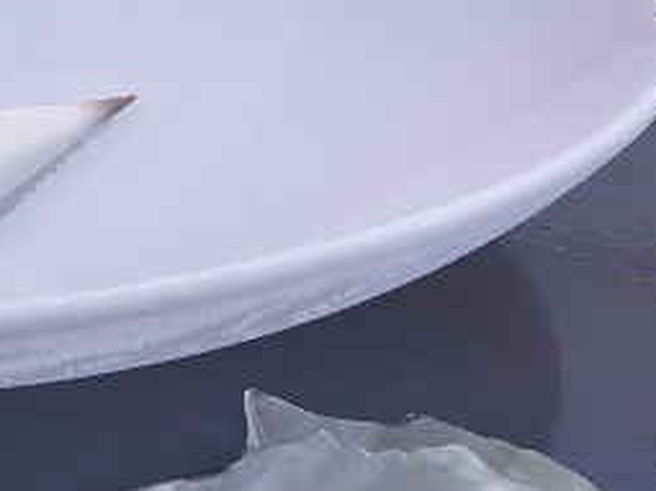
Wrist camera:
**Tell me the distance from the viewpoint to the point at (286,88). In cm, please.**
32.0 centimeters

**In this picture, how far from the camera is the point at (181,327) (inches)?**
5.5 inches

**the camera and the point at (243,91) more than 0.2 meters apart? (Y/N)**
Y

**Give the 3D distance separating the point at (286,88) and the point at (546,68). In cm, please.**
8.4 centimeters

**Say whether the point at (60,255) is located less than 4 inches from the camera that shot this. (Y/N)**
N

